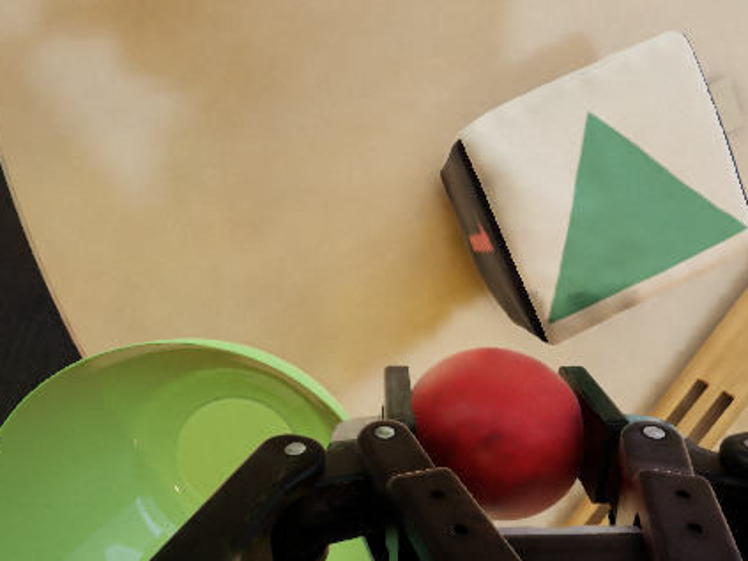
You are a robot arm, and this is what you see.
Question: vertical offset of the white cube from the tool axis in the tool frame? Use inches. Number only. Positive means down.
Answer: -1.9

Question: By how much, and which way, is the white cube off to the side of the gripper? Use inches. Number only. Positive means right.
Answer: 1.3

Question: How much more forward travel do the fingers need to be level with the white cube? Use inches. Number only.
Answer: 1.5

